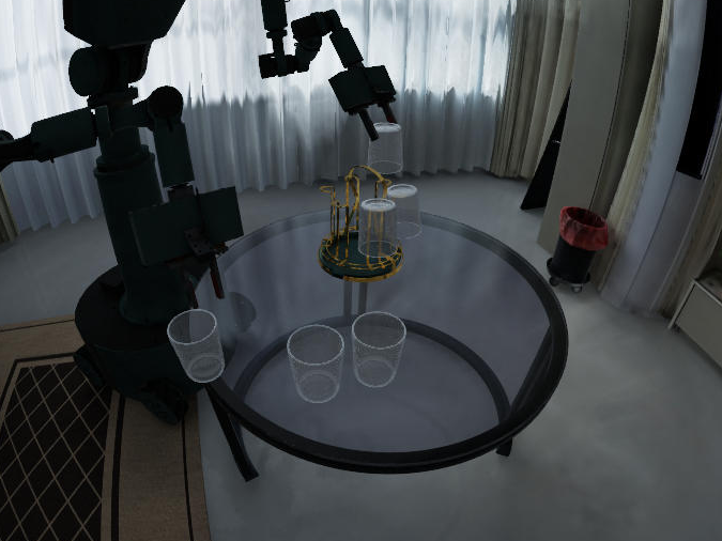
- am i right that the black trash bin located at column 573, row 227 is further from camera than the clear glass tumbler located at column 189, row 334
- yep
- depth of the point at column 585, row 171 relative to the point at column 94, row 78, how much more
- 915 mm
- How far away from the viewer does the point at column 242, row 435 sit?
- 923 mm
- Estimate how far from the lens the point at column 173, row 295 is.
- 930 mm
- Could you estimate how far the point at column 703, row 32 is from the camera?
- 766 mm
